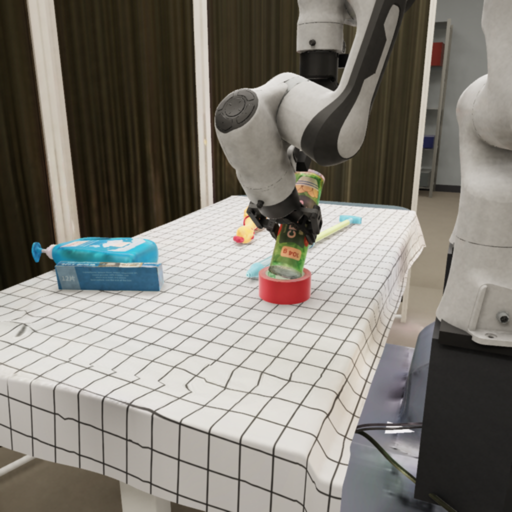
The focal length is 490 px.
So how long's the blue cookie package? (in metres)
Looks like 0.210m.
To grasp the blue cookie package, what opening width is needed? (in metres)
Somewhere near 0.058m.
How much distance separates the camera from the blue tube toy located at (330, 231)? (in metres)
1.357m, roughly.
